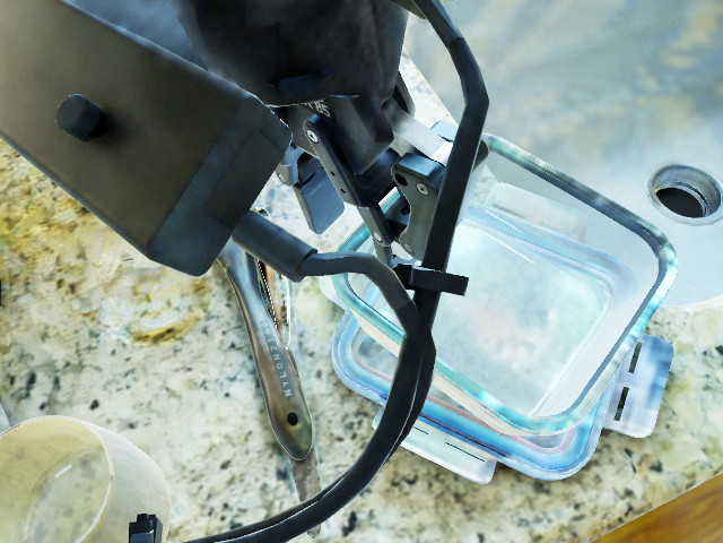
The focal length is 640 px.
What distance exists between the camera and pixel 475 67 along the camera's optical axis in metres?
0.14

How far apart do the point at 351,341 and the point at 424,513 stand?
112 millimetres

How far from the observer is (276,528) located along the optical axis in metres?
0.15

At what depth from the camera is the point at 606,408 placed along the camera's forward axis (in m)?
0.39

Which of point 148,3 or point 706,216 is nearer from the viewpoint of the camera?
point 148,3

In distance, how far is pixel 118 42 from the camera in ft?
0.45

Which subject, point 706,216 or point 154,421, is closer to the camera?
point 154,421

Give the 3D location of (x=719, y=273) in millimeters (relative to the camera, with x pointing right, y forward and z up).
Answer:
(420, 746, -2)

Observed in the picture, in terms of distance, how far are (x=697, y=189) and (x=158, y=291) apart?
2.369 ft

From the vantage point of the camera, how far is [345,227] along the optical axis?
0.47m

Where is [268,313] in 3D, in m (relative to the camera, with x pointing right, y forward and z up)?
(-0.060, 0.412, -0.027)

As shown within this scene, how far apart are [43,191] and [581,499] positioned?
0.43 meters

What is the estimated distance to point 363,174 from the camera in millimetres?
257

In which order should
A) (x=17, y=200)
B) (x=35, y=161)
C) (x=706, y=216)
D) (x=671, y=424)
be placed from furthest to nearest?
(x=706, y=216)
(x=17, y=200)
(x=671, y=424)
(x=35, y=161)

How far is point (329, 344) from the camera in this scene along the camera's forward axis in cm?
41.9

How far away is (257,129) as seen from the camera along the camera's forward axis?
12.4cm

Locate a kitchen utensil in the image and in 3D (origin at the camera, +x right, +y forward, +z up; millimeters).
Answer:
(286,386), at (-46, 387, -70)

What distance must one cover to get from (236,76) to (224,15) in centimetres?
2.3
